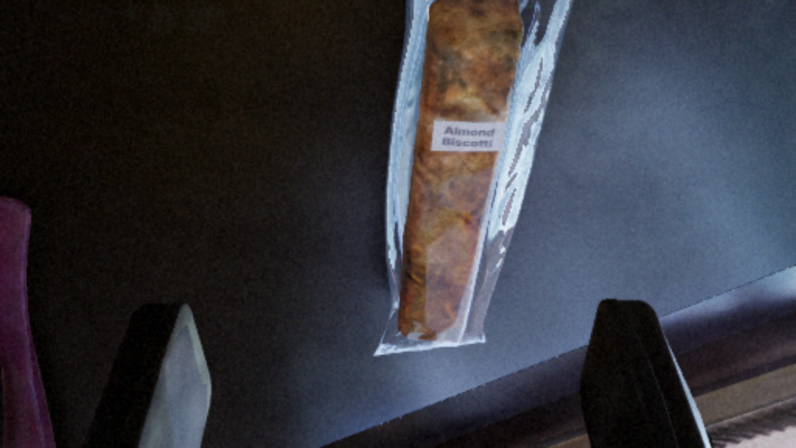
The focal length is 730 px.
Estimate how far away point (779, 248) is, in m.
0.27
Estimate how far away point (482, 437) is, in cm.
98.0
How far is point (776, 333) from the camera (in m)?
0.85
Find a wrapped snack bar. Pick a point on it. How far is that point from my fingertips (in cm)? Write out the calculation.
Where the fingertips would meet: pixel (396, 321), depth ≈ 10.8 cm
Wrapped snack bar: pixel (470, 123), depth ≈ 19.9 cm
Ahead = object depth - fingertip depth = 19.9 - 10.8 = 9.1 cm
Right of the fingertips ≈ 2.0 cm
Down from the fingertips ≈ -4.2 cm
Straight-line distance = √(ahead² + right² + down²) = √(9.1² + 2.0² + (-4.2)²) = 10.2 cm
